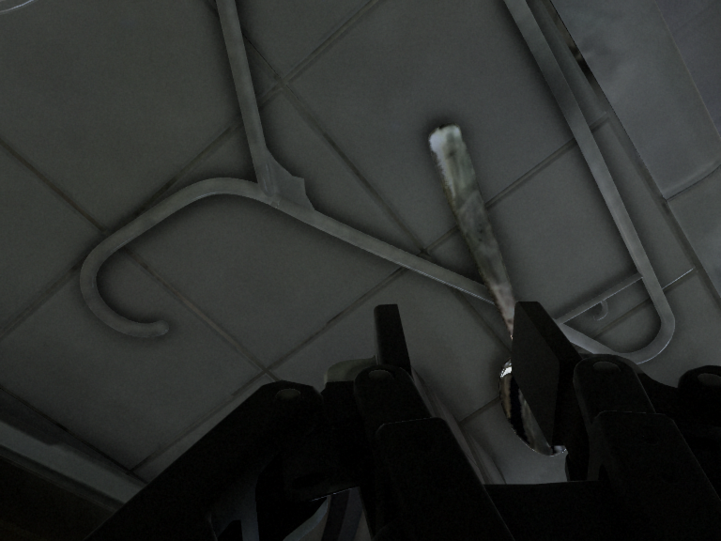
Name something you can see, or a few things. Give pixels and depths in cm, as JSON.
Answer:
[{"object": "plastic clothes hanger", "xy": [273, 192], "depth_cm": 28.4}, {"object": "utensil", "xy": [483, 243], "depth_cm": 30.6}]

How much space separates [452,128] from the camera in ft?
0.914

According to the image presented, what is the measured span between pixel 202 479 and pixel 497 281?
24.1 centimetres

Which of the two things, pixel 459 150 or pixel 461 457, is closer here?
pixel 461 457

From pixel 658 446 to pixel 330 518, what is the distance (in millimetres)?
230

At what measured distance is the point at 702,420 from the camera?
0.369 feet

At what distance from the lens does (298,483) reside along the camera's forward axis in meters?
0.114

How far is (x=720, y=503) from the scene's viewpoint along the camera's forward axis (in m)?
0.078

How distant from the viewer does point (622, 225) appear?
31.1cm

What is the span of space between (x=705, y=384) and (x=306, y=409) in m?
0.074

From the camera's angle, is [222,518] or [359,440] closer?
[222,518]

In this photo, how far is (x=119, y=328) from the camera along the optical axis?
0.309m

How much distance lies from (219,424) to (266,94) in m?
0.197

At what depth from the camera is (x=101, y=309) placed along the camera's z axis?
30.4 centimetres

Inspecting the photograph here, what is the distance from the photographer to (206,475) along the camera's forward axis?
0.302 feet

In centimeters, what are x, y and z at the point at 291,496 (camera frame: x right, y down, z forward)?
(-1.3, 4.3, 11.4)

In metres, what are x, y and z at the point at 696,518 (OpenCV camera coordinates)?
(0.042, 0.031, 0.076)

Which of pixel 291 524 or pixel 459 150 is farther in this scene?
pixel 459 150
